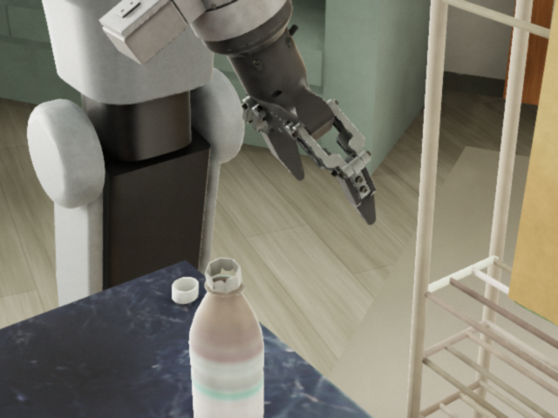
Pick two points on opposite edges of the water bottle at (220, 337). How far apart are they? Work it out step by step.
Physical size ≈ 6.4 cm
Endpoints: (189, 337), (263, 337)
Size in the image = 263 - 189 = 74 px
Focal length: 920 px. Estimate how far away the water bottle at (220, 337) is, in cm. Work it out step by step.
Distance = focal length × physical size / size in the image = 920 × 6.4 / 74 = 79.6 cm
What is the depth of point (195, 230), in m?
1.34
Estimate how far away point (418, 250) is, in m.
1.53
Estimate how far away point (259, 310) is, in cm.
234.4
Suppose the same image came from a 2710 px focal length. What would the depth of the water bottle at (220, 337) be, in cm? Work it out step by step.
Distance = focal length × physical size / size in the image = 2710 × 6.4 / 74 = 234.4 cm
